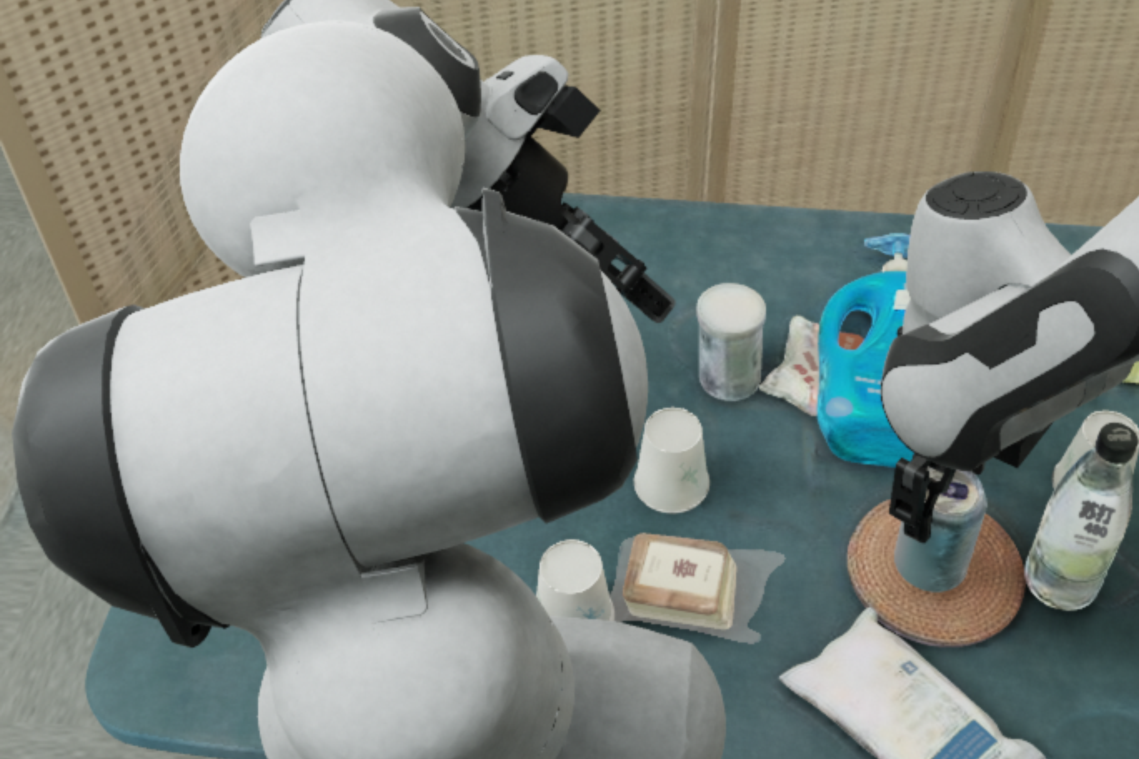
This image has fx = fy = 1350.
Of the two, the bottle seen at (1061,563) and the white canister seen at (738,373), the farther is the white canister.
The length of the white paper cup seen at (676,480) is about 0.1m.
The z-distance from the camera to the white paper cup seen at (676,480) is 1.2m.
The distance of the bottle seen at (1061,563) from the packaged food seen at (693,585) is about 0.3m.
